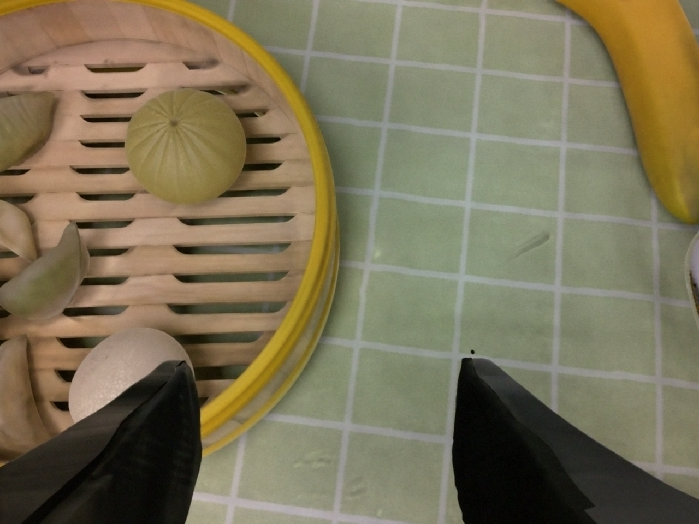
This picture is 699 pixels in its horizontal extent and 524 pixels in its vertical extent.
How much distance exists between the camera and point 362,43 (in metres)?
0.355

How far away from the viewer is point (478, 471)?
101 millimetres

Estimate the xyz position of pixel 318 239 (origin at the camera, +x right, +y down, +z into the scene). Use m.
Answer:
(-0.013, -0.009, 0.253)

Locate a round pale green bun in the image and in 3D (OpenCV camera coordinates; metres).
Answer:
[199,158], at (-0.063, -0.044, 0.269)

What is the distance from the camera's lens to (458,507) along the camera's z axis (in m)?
0.288

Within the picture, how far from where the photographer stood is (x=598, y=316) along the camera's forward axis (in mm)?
310

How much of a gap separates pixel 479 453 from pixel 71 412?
19.2cm

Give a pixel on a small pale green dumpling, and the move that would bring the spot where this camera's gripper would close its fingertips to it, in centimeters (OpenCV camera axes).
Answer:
(57, 290), offset (-12.2, -1.3, 15.5)

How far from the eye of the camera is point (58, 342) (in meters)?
0.284

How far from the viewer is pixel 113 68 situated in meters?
0.343

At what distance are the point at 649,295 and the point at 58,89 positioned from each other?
0.311 m

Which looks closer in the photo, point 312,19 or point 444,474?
point 444,474

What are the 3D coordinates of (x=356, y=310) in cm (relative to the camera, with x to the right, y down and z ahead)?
(0.3, 2.4, 31.3)

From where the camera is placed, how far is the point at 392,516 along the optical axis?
0.943 feet

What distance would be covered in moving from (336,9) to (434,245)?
15.0cm

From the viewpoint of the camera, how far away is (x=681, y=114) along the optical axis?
30.0cm

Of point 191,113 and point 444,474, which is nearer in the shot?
point 191,113

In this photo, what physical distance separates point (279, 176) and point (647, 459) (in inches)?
8.45

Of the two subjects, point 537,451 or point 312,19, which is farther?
point 312,19
